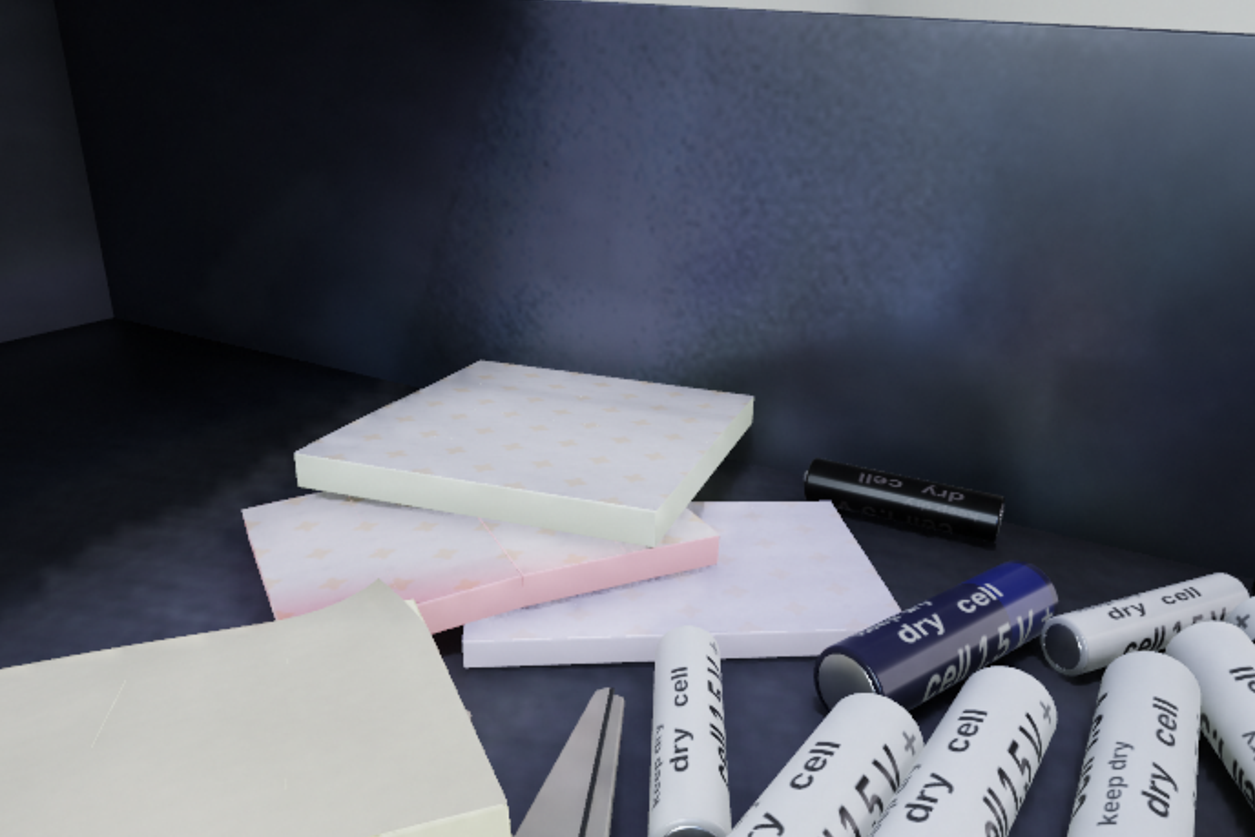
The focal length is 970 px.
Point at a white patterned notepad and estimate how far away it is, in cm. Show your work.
Position in the image: (462, 456)
Opposite edges: (348, 424), (713, 472)
Apparent size = √((713 - 348)² + (472 - 424)²) = 368 px
Actual size ≈ 7.8 cm
Depth = focal length × actual size / apparent size = 970 × 7.8 / 368 = 20.6 cm
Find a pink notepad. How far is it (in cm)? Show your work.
Position in the image: (336, 544)
Opposite edges: (255, 556), (654, 576)
Apparent size = √((654 - 255)² + (576 - 556)²) = 400 px
Actual size ≈ 7.0 cm
Depth = focal length × actual size / apparent size = 970 × 7.0 / 400 = 17.0 cm
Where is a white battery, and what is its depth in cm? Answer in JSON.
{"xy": [874, 748], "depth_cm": 12.5}
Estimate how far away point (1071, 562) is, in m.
0.207
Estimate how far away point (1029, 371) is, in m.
0.209
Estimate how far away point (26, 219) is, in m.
0.296
